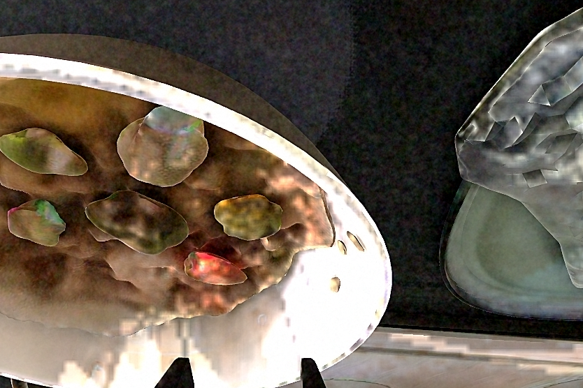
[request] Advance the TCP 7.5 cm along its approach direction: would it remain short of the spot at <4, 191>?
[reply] No
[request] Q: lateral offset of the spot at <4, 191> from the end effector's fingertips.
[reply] Maybe 7.9 cm to the left.
